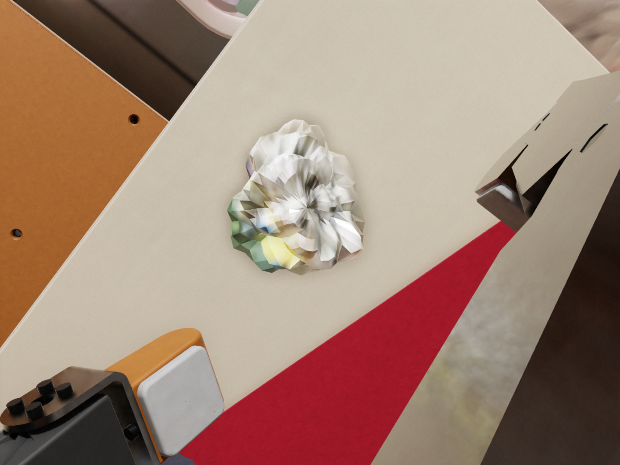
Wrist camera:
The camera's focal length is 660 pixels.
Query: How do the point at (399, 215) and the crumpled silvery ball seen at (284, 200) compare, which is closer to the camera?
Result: crumpled silvery ball seen at (284, 200)
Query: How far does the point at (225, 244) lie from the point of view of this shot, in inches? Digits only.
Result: 10.0
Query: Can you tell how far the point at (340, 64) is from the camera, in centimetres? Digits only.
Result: 25.2
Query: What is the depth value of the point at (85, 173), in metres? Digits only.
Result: 0.716
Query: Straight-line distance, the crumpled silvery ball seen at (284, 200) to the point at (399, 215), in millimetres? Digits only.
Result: 57
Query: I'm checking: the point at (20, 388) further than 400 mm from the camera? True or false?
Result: false
